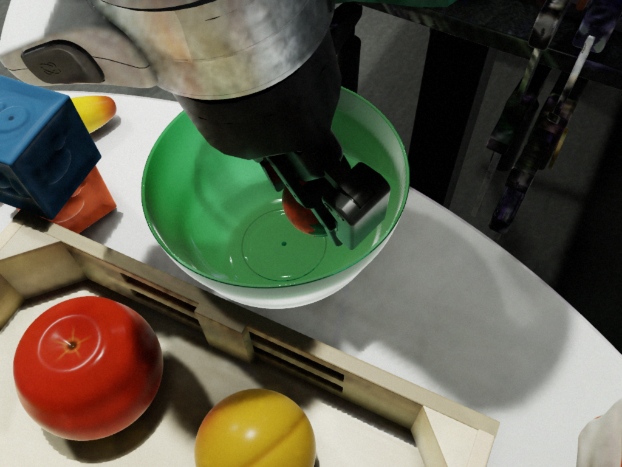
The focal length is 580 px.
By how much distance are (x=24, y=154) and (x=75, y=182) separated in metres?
0.048

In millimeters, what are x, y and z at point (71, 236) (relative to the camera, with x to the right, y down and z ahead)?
(-141, 2, 345)

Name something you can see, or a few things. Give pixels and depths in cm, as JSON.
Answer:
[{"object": "red fruit", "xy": [77, 385], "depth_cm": 28.4}]

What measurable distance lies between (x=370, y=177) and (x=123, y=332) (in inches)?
5.87

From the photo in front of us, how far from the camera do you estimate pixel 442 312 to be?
0.373 metres

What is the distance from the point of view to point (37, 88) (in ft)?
1.097

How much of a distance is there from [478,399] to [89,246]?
0.804 feet

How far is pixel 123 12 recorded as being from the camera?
0.601 feet

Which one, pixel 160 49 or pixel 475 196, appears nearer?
pixel 160 49

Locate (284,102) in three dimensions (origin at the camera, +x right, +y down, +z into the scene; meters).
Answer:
(-0.011, -0.053, 0.237)

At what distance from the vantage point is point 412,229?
40.7 centimetres

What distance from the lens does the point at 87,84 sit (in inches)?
60.66

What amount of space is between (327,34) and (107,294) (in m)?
0.229

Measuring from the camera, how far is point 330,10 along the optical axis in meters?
0.217

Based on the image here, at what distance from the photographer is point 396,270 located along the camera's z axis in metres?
0.390

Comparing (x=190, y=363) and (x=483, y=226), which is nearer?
(x=190, y=363)

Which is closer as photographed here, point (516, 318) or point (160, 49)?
point (160, 49)

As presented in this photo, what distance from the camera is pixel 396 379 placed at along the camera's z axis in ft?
0.965
